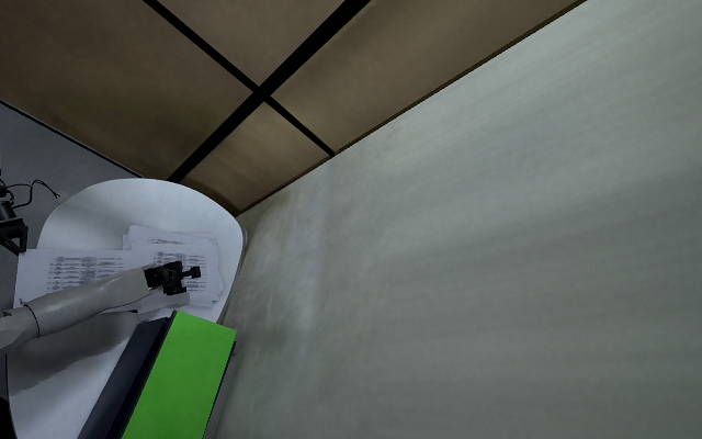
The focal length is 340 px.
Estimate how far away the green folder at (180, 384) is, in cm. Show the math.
Actual size ≈ 21.9 cm
Endpoints: (147, 373), (214, 396)
Size in the image = √((214 − 147)² + (396 − 373)²) = 71 px
Depth = focal length × actual size ÷ size in the image = 340 × 21.9 ÷ 71 = 104.9 cm
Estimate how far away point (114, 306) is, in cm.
98.4
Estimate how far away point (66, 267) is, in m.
1.111
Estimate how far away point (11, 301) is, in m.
1.512
